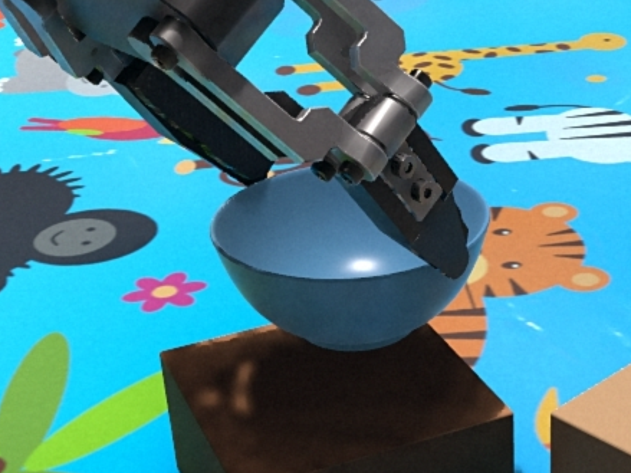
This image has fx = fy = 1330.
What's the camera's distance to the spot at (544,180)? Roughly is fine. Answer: 0.63 m
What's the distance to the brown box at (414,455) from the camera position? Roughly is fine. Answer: 0.36 m
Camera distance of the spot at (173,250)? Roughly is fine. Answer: 0.59 m
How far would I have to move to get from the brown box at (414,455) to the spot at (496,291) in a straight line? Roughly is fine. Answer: 0.18 m
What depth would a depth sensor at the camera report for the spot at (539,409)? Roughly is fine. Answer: 0.45 m
